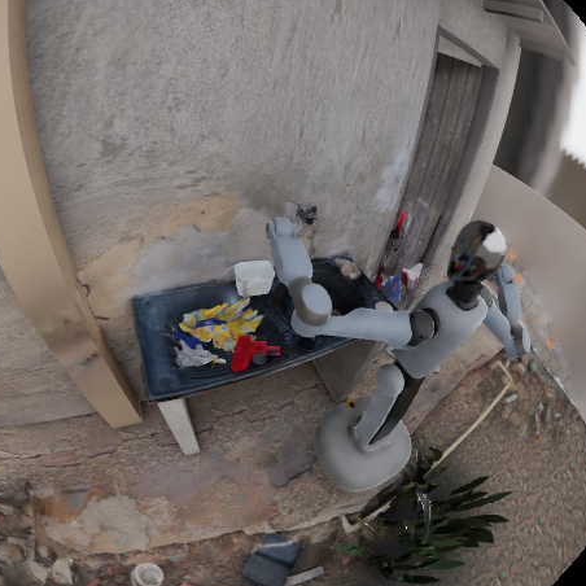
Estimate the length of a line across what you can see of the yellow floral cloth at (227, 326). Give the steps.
True size: about 32.6 cm
Edge pixels: (193, 336), (264, 317)
Apparent size = sqrt((264 - 193)^2 + (336 - 317)^2) = 73 px
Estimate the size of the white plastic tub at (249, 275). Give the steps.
True size: about 16.4 cm
Edge pixels: (252, 260), (257, 295)
Apparent size = sqrt((257 - 252)^2 + (295 - 260)^2) = 35 px
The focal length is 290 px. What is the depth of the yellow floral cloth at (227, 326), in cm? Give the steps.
Depth = focal length * true size / apparent size = 290 * 32.6 / 73 = 129.5 cm
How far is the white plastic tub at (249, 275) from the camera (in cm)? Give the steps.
Depth = focal length * true size / apparent size = 290 * 16.4 / 35 = 135.9 cm
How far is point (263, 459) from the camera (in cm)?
154.9
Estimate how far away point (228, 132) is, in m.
0.923
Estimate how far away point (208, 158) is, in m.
0.961
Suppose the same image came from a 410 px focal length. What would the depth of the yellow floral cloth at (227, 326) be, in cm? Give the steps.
Depth = focal length * true size / apparent size = 410 * 32.6 / 73 = 183.1 cm
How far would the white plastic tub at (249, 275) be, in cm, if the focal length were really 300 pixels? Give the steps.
Depth = focal length * true size / apparent size = 300 * 16.4 / 35 = 140.6 cm
